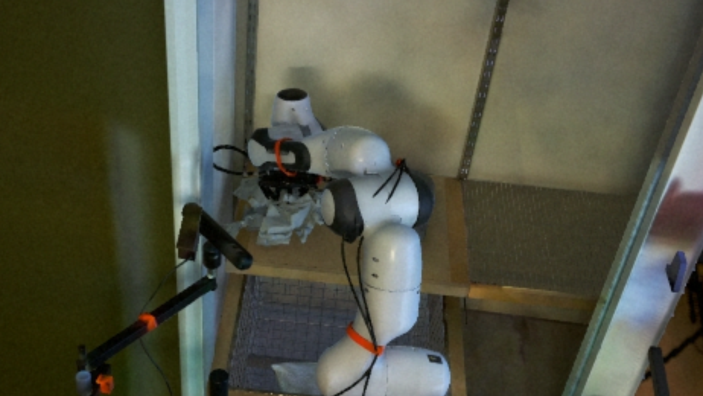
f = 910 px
For this image, is the metal frame post @ (650, 188) less than 3.3 feet away from the camera? Format: JSON
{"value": false}

Of point (359, 60) and point (29, 25), which lies nearer to the camera? Format: JSON
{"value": "point (29, 25)"}

Camera-to-point (477, 122) range in feet? Format: JSON
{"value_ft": 8.1}

How far apart, point to point, are point (513, 15) and the metal frame post @ (650, 188) in feet? Format: JSON
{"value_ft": 2.4}

How much greater is the camera distance to point (557, 166) than to point (181, 320) in feet? Format: JSON
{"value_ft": 2.2}

How far from the camera would you say point (265, 259) is in feet? Format: JSON
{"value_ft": 7.3}

What depth would a depth sensor at the camera report for point (513, 15) in feet? Format: JSON
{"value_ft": 7.5}

